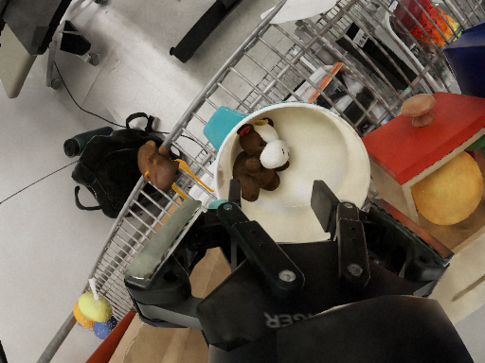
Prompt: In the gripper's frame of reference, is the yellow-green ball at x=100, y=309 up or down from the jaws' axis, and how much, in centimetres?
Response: Move the gripper 29.6 centimetres down.

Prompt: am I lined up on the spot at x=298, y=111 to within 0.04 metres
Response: No.

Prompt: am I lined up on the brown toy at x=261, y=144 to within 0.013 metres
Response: No.

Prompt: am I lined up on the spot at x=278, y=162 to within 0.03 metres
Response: Yes.

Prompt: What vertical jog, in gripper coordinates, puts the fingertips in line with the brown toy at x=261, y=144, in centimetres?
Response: You'd move 2.7 centimetres up.

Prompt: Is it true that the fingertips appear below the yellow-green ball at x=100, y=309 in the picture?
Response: No.

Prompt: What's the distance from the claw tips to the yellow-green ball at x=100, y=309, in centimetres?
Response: My estimate: 42.7 centimetres.

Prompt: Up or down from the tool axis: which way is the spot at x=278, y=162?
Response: Move up.

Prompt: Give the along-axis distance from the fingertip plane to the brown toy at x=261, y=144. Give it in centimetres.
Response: 3.2 centimetres or so.

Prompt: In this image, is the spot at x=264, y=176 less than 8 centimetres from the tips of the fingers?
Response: Yes.

